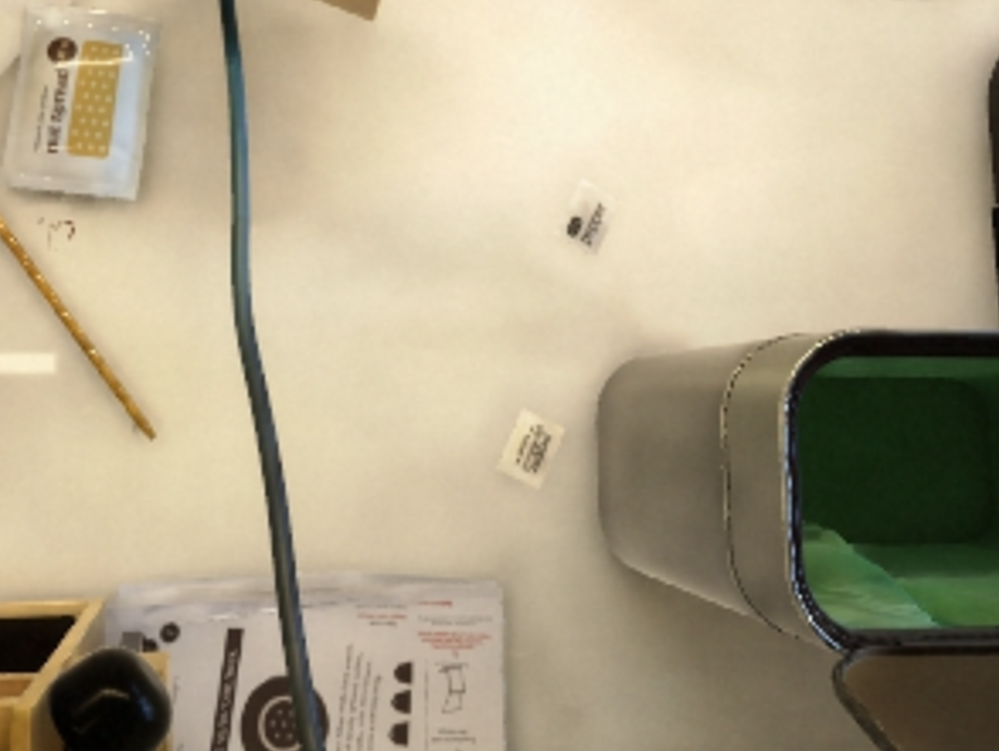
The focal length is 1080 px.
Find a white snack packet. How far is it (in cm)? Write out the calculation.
Pixel: (62, 130)
Endpoints: (67, 193), (94, 10)
Size in the image = √((94 − 67)² + (193 − 10)²) = 185 px
Physical size ≈ 10.6 cm
Depth = focal length × physical size / size in the image = 1080 × 10.6 / 185 = 61.9 cm
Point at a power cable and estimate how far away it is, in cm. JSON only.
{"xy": [270, 443], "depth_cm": 42.1}
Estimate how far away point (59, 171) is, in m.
0.587
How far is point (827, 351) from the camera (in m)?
0.409
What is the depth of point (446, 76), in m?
0.629
